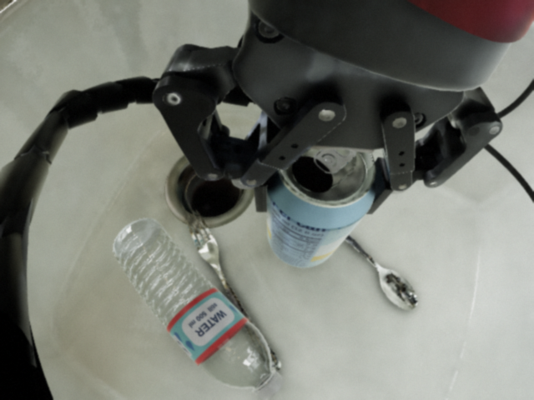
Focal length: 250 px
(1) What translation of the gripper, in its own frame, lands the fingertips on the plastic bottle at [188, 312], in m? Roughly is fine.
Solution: Move 0.09 m to the left, 0.08 m down and 0.04 m forward.
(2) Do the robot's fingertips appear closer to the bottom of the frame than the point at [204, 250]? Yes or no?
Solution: No.
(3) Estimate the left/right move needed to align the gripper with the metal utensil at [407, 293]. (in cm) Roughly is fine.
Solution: It's 12 cm to the right.
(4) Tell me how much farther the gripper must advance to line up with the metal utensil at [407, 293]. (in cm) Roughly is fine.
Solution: 9 cm along the approach axis.
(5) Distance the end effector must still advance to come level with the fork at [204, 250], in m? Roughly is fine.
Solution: Close to 0.10 m.
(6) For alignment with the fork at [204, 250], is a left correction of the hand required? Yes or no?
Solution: Yes
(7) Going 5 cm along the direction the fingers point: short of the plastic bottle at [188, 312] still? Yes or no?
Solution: No
